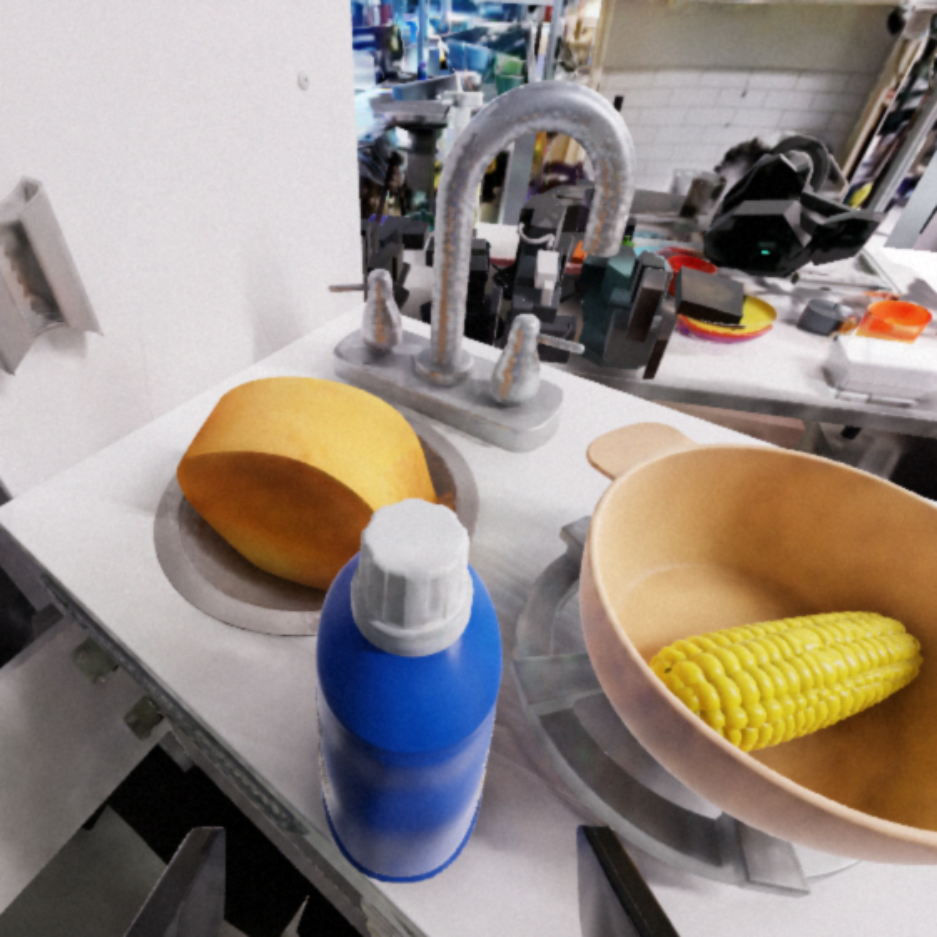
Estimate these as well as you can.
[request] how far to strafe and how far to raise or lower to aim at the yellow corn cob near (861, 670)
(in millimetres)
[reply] 126 right; 27 up
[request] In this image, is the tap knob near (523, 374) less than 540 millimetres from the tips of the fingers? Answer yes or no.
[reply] Yes
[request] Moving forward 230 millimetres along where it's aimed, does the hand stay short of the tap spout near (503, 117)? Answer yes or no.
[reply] No
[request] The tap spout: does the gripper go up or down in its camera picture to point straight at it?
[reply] up
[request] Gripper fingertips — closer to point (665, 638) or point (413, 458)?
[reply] point (665, 638)
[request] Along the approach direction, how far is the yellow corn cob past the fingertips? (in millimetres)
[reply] 35
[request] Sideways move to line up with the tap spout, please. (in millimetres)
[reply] 47 right
